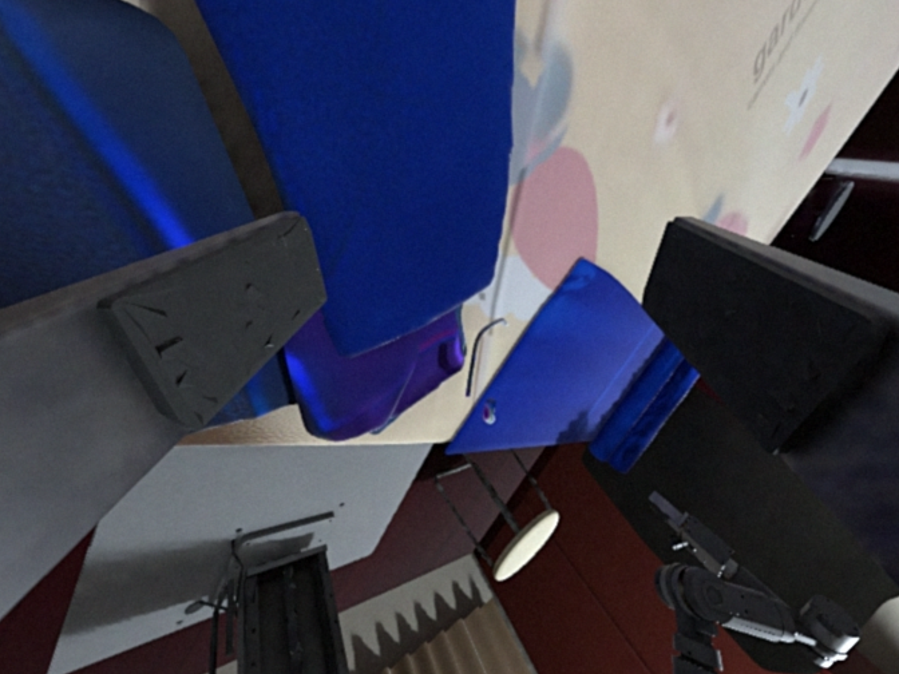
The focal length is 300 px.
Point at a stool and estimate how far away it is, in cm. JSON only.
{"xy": [521, 547], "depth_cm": 106.0}
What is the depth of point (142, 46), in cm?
10.0
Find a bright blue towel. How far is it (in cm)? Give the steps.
Pixel: (593, 348)
Endpoints: (513, 447), (628, 291)
Span in the image = √((628 - 513)² + (447 - 291)²) = 194 px
Physical span ≈ 29.7 cm
Distance = focal length × physical span / span in the image = 300 × 29.7 / 194 = 45.9 cm
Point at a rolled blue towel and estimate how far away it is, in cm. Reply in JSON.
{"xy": [658, 415], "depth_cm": 63.0}
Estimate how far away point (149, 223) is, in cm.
12.0
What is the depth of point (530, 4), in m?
0.198
